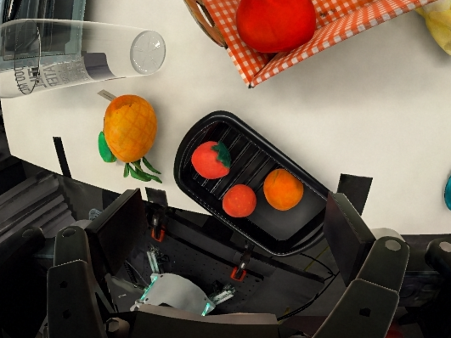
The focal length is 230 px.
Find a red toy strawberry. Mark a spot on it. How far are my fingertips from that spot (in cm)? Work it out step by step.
Where the fingertips would meet: at (233, 199), depth: about 11.3 cm
Red toy strawberry: at (216, 163), depth: about 29.3 cm
Ahead = object depth - fingertip depth = 29.3 - 11.3 = 18.0 cm
Right of the fingertips: about -4.0 cm
Down from the fingertips: about -0.7 cm
Total distance = sqrt(ahead^2 + right^2 + down^2) = sqrt(18.0^2 + (-4.0)^2 + (-0.7)^2) = 18.5 cm
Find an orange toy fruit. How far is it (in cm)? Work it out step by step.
Position in the image: (289, 194)
Edge pixels: (265, 177), (298, 202)
Size in pixels = sqrt((298 - 265)^2 + (202 - 177)^2) = 41 px
Actual size: about 5.6 cm
Distance = focal length * actual size / size in pixels = 230 * 5.6 / 41 = 31.4 cm
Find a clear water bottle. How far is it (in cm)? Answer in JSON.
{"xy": [137, 53], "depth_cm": 24.1}
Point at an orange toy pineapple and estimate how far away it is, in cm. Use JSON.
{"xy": [130, 132], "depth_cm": 28.0}
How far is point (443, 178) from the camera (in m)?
0.278
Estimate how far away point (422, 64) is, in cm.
23.8
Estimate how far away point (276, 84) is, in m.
0.292
